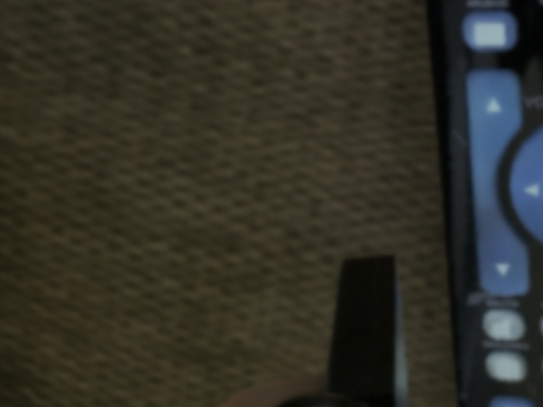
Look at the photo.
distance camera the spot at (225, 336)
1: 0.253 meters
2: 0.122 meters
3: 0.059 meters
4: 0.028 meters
1
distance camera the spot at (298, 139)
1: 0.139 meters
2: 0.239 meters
2
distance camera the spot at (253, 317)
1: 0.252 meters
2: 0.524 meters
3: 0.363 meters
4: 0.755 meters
1
